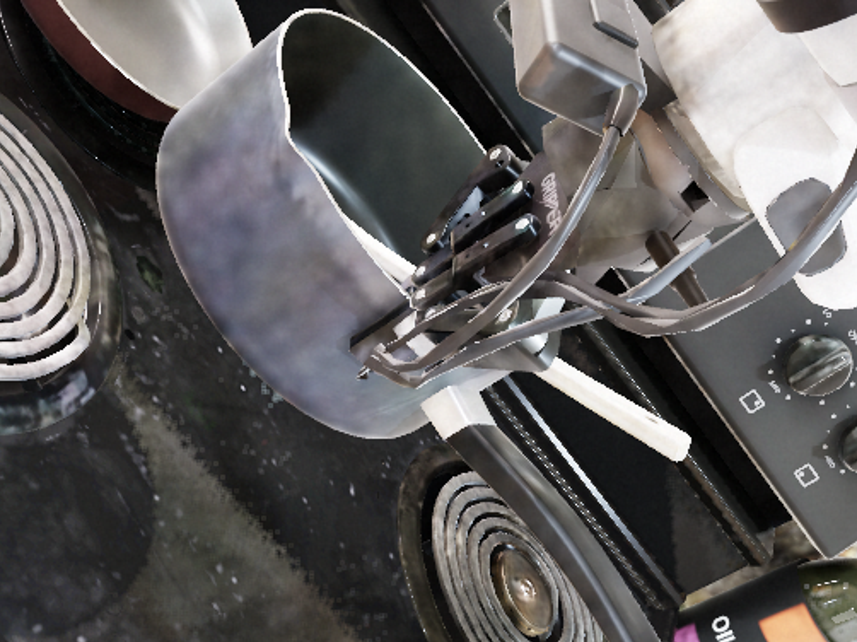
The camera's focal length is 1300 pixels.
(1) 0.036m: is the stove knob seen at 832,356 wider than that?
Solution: Yes
